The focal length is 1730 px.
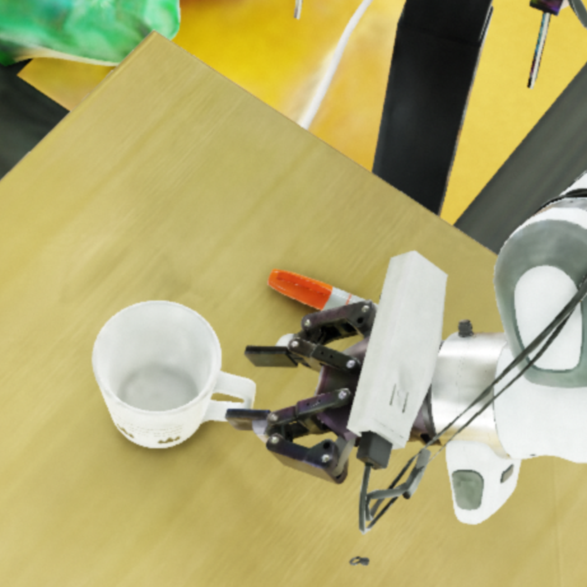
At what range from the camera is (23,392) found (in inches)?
53.48

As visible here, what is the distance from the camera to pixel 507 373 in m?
1.16

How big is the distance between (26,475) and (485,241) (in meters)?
1.11

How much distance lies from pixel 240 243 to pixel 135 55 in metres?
0.21

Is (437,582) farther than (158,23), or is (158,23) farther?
(158,23)

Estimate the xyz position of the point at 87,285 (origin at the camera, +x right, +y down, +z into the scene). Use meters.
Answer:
(-0.168, -0.006, 1.407)

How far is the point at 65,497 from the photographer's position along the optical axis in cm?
132.0

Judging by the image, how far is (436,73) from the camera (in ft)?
5.71

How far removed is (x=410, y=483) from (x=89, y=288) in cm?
35.5

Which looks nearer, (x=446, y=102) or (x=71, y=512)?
(x=71, y=512)

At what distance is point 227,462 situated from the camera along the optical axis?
1.34 metres

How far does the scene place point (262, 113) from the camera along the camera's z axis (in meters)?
1.50

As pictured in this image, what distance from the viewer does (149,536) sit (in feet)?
4.29

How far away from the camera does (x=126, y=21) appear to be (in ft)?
7.21

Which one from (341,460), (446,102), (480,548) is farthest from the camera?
(446,102)

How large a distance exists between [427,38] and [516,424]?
2.069ft

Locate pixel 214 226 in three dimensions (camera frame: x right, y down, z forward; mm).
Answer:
(-66, -56, 1441)
